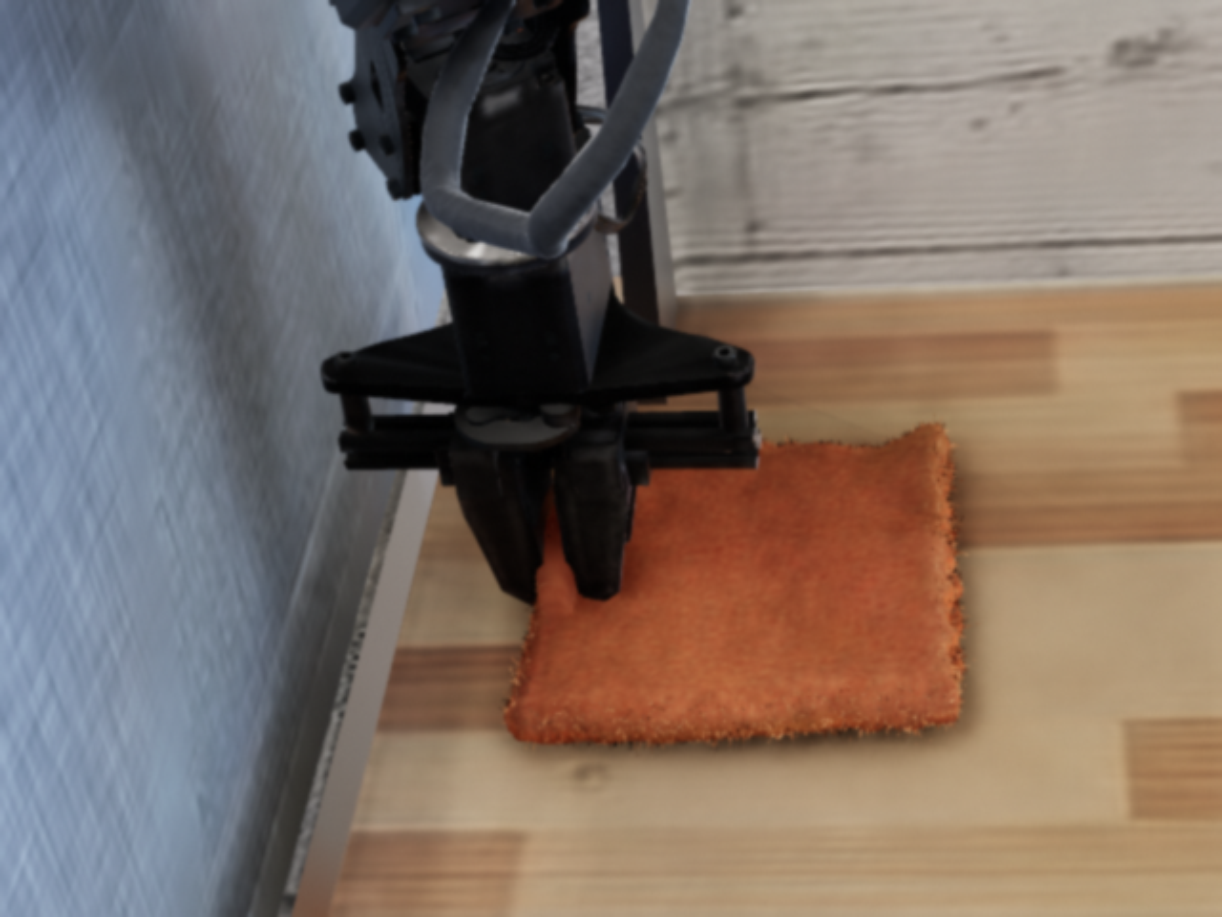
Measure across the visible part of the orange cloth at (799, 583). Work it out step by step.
Physical span ≈ 10.2 cm
Edges: (536, 600), (961, 574)
Span in pixels = √((961 − 536)² + (600 − 574)²) = 426 px
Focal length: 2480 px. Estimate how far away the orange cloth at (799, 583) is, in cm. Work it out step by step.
Distance from the camera = focal length × physical span ÷ span in pixels = 2480 × 10.2 ÷ 426 = 59.4 cm
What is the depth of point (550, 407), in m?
0.567
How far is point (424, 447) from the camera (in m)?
0.586
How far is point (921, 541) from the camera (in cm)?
59.3
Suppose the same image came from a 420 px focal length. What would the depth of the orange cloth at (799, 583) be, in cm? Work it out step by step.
Distance from the camera = focal length × physical span ÷ span in pixels = 420 × 10.2 ÷ 426 = 10.1 cm
